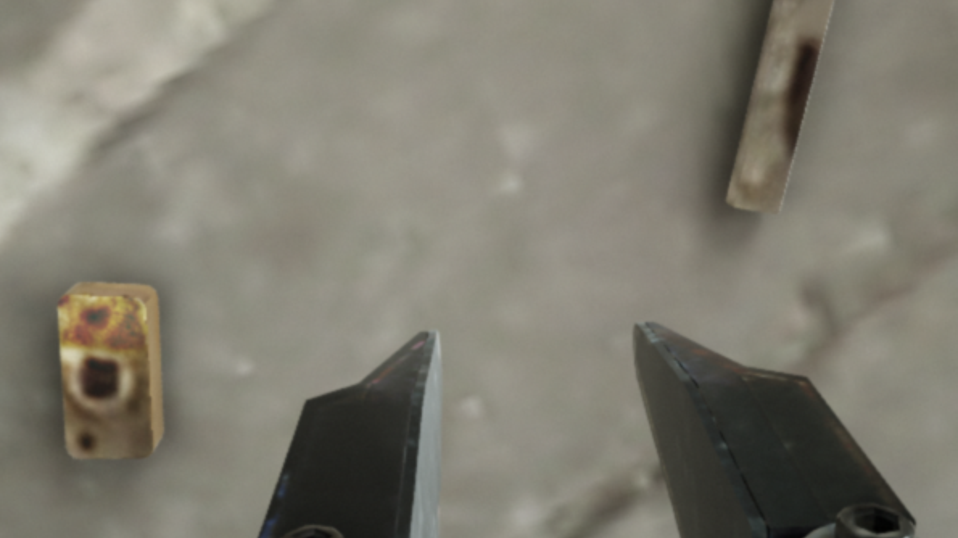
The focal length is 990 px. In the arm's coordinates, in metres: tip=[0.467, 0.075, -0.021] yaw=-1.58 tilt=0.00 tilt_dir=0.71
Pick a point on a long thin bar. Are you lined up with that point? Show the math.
Long thin bar: pixel (792, 12)
Where the gripper would land: (513, 200)
Error right in the picture: about 0.056 m
Error up in the picture: about 0.037 m
Picture right, in the arm's axes = (cos(yaw), sin(yaw)) = (cos(-1.58), sin(-1.58)) = (-0.009, -1.000)
Picture up, in the arm's axes = (-sin(yaw), cos(yaw)) = (1.000, -0.009)
Move = error right * picture right + error up * picture up = 0.056 * (-0.009, -1.000) + 0.037 * (1.000, -0.009) = (0.036, -0.056) m
New position = tip + move = (0.467, 0.075) + (0.036, -0.056) = (0.503, 0.019) m
Distance to move = sqrt(0.036^2 + (-0.056)^2) = 0.067 m
Lined up (within 0.02 m)? 0.067 >= 0.02, so no
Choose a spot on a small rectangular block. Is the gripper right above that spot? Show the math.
Small rectangular block: pixel (128, 384)
Where the gripper would land: (513, 200)
Error right in the picture: about -0.086 m
Error up in the picture: about -0.034 m
Picture right, in the arm's axes = (cos(yaw), sin(yaw)) = (cos(-1.58), sin(-1.58)) = (-0.009, -1.000)
Picture up, in the arm's axes = (-sin(yaw), cos(yaw)) = (1.000, -0.009)
Move = error right * picture right + error up * picture up = -0.086 * (-0.009, -1.000) + (-0.034) * (1.000, -0.009) = (-0.033, 0.086) m
New position = tip + move = (0.467, 0.075) + (-0.033, 0.086) = (0.434, 0.161) m
Distance to move = sqrt((-0.033)^2 + 0.086^2) = 0.092 m
Lined up (within 0.02 m)? 0.092 >= 0.02, so no
